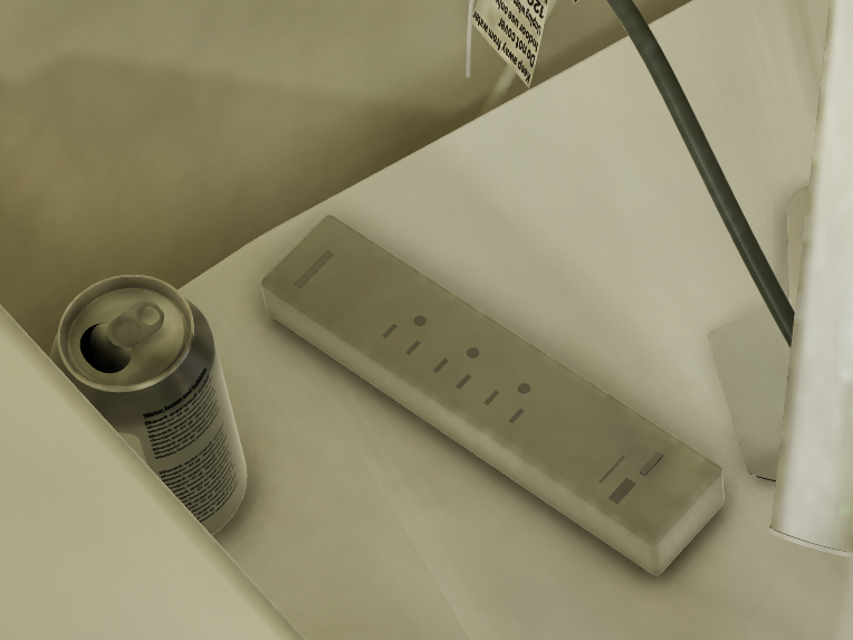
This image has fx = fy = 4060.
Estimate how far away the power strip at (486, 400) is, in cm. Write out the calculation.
Physical size ≈ 5.1 cm
Edges: (458, 443), (526, 340)
Apparent size = √((526 − 458)² + (443 − 340)²) = 123 px
Depth = focal length × physical size ÷ apparent size = 4060 × 5.1 ÷ 123 = 168.3 cm
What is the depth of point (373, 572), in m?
1.665
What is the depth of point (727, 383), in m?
1.701
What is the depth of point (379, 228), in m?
1.764
